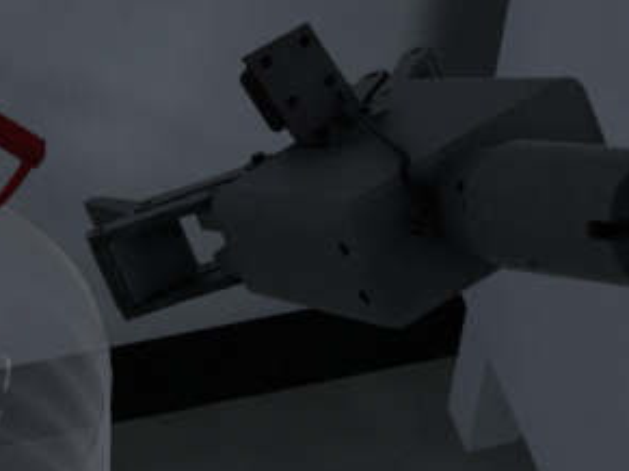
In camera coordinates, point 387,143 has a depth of 0.89 meters.
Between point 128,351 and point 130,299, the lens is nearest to point 130,299.
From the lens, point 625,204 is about 0.80 meters away.
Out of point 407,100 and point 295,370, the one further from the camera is point 295,370.
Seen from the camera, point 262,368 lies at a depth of 2.16 meters.
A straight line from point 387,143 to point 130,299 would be 0.13 meters long.
